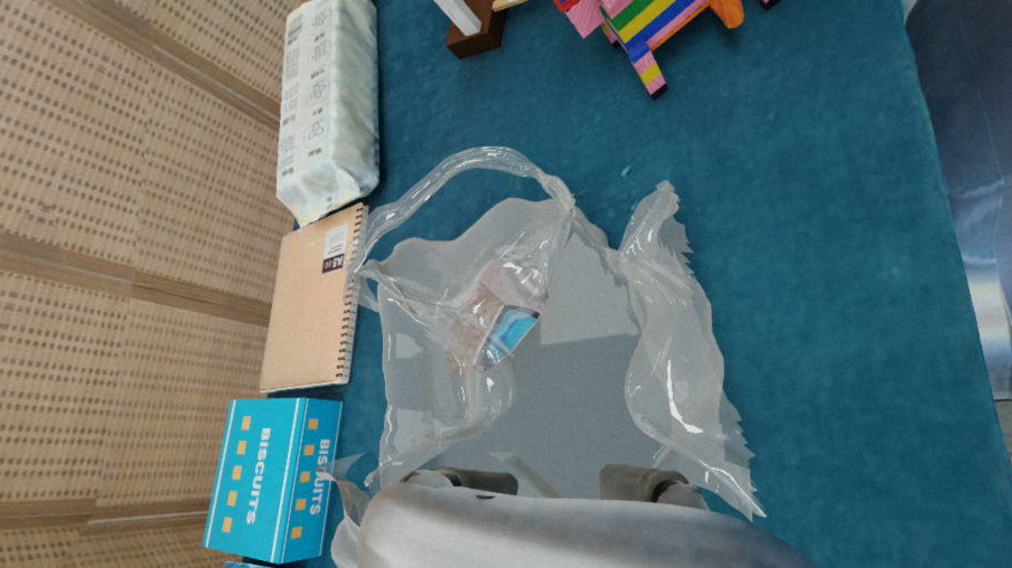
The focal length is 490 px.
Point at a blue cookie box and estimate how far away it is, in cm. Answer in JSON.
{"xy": [280, 520], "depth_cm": 48.1}
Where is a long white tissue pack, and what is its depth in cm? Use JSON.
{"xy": [318, 56], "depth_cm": 61.6}
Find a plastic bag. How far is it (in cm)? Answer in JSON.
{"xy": [596, 367], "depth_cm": 40.9}
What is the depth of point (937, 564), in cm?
27.9
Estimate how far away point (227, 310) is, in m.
1.218
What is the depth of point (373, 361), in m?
0.540
